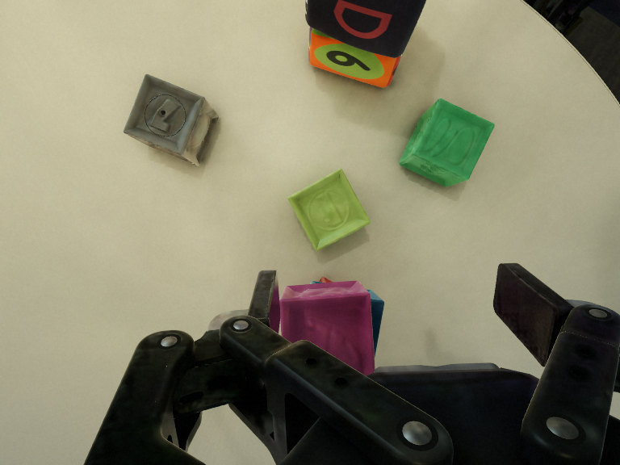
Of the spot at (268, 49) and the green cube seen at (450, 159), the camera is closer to the green cube seen at (450, 159).
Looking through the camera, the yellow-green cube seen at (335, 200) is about 0.343 metres away.
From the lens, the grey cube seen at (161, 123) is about 0.342 metres away.
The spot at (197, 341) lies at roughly 0.114 metres from the camera.
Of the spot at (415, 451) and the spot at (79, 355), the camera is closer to the spot at (415, 451).
